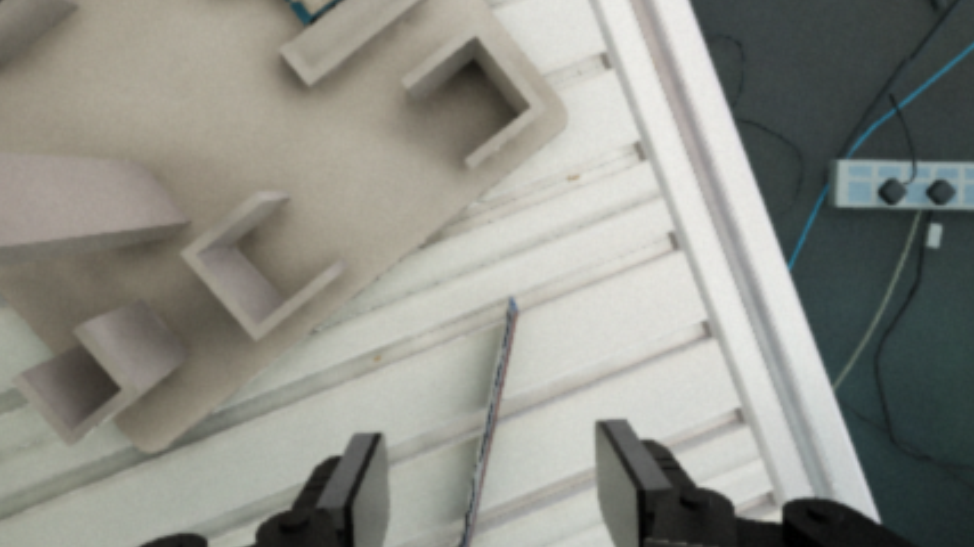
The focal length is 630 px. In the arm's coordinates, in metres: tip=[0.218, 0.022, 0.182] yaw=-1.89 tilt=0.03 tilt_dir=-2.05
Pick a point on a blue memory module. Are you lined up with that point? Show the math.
Blue memory module: pixel (468, 529)
Spot straight below the gripper: (476, 345)
Offset right in the picture ≈ -0.008 m
Offset up in the picture ≈ -0.063 m
Picture right, in the arm's axes = (cos(yaw), sin(yaw)) = (cos(-1.89), sin(-1.89)) = (-0.314, -0.949)
Picture up, in the arm's axes = (-sin(yaw), cos(yaw)) = (0.949, -0.314)
Move = offset right × picture right + offset up × picture up = -0.008 × (-0.314, -0.949) + (-0.063) × (0.949, -0.314) = (-0.057, 0.027) m
New position = tip + move = (0.218, 0.022) + (-0.057, 0.027) = (0.161, 0.049) m
Distance to move = √((-0.057)² + 0.027²) = 0.063 m
Lined up (within 0.02 m)? 0.063 ≥ 0.02, so no
